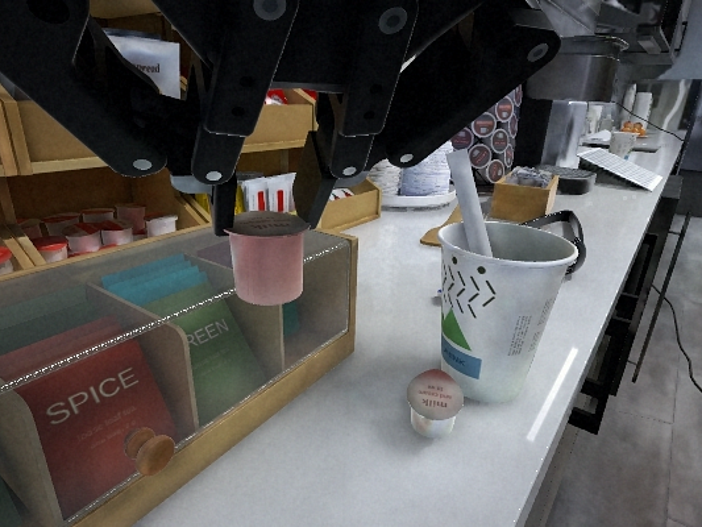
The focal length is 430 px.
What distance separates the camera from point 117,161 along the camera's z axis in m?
0.111

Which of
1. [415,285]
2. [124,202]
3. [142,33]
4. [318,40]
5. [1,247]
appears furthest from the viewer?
[124,202]

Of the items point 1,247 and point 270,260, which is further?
point 1,247

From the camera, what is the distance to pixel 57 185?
47.2 centimetres

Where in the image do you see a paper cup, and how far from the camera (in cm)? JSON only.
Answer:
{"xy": [489, 308], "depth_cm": 26.8}

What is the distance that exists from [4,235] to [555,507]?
1.409 meters

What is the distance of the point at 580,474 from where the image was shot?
133.1cm

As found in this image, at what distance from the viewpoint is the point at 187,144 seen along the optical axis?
0.120 metres

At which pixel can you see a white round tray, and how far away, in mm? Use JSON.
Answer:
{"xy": [427, 202], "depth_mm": 792}

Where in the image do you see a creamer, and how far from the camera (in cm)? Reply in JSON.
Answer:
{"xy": [265, 253], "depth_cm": 15.8}

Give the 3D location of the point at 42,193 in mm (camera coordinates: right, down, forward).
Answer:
(-327, -75, 463)

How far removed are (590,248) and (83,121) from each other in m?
0.675

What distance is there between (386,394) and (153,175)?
0.373m

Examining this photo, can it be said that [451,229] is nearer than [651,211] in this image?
Yes

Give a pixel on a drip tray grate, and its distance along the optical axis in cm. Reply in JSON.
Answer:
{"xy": [627, 170], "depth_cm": 118.8}

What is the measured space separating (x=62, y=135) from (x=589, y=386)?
82.0cm

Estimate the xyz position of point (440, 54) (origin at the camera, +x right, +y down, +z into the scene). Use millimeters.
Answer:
(27, -64, 132)

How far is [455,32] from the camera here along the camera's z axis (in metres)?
0.126

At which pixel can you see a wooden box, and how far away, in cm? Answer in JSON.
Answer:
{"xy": [510, 199], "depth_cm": 74.7}

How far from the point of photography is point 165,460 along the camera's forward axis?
196mm

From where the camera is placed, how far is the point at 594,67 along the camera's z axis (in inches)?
35.42

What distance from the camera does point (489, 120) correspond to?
2.882 ft
